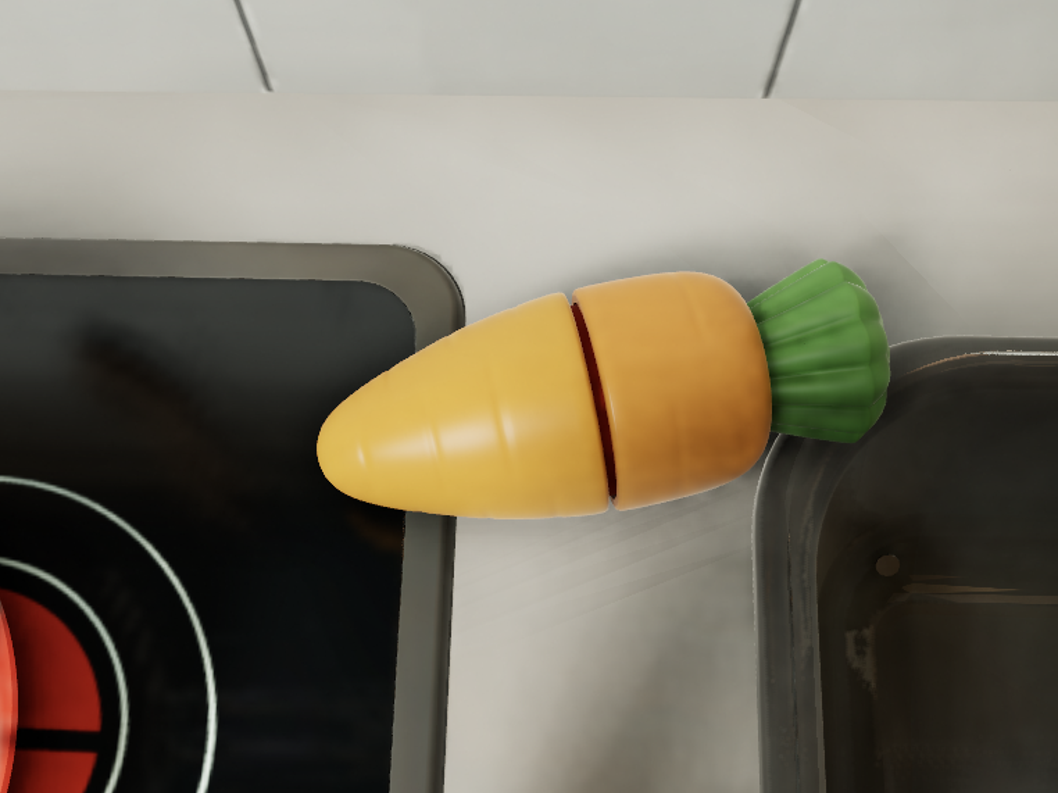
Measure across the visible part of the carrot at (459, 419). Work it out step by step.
True span ≈ 2.9 cm
Opposite edges: (443, 337), (479, 517)
Apparent span = √((479 − 443)² + (517 − 337)²) = 184 px
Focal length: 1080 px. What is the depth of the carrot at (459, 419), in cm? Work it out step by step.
Distance = focal length × true span ÷ apparent span = 1080 × 2.9 ÷ 184 = 17.0 cm
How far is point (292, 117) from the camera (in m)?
0.21
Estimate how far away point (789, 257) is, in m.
0.20
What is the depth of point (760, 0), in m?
0.19
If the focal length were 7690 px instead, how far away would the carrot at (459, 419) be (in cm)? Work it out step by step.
Distance = focal length × true span ÷ apparent span = 7690 × 2.9 ÷ 184 = 121.2 cm
